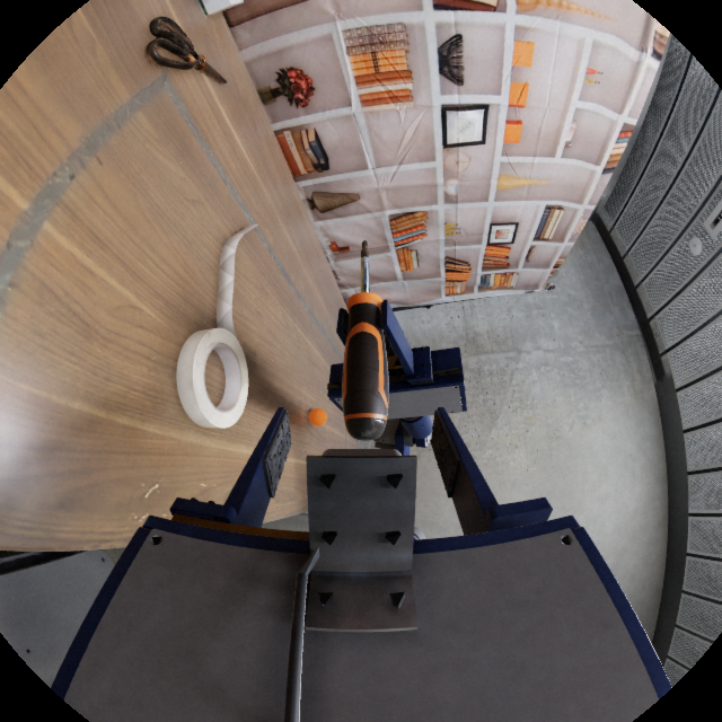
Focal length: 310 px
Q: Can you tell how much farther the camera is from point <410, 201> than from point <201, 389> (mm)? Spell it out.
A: Four hundred forty-four millimetres
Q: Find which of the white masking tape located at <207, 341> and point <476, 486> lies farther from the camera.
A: The white masking tape located at <207, 341>
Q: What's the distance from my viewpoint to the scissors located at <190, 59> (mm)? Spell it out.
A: Two hundred nineteen millimetres
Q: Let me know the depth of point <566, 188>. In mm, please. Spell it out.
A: Six hundred thirty millimetres
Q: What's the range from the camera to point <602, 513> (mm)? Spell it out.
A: Nine hundred sixty-seven millimetres
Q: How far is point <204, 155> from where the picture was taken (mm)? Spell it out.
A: Three hundred thirteen millimetres
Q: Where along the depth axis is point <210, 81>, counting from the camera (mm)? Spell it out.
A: Two hundred eighty-six millimetres
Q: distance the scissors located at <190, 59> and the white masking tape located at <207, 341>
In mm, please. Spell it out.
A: Three hundred eighty-one millimetres
